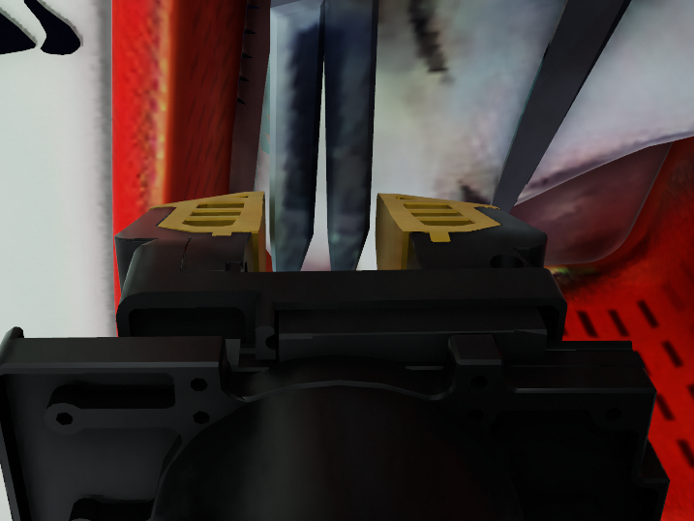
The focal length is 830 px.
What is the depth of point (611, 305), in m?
0.412
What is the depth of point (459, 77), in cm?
32.5
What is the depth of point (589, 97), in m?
0.338
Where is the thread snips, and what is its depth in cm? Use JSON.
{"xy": [325, 24], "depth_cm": 18.7}
